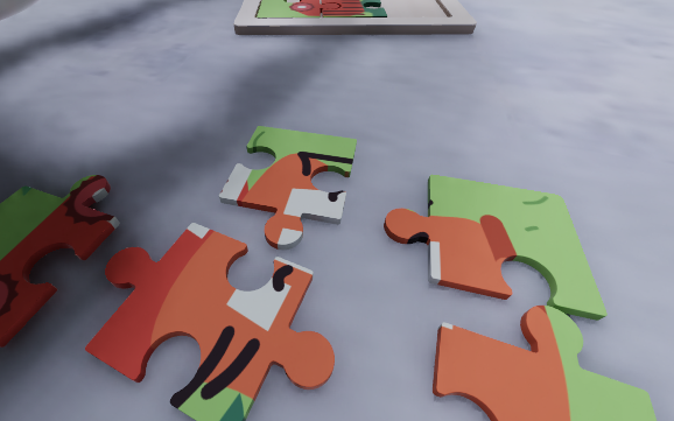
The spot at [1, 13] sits 0.025 m from the camera.
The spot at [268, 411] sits 0.048 m from the camera.
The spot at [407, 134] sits 0.097 m from the camera.
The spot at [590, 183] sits 0.089 m from the camera.
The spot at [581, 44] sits 0.145 m from the camera.
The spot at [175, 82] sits 0.108 m from the camera.
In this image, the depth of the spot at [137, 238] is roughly 0.065 m.
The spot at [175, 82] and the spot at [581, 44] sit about 0.166 m from each other.
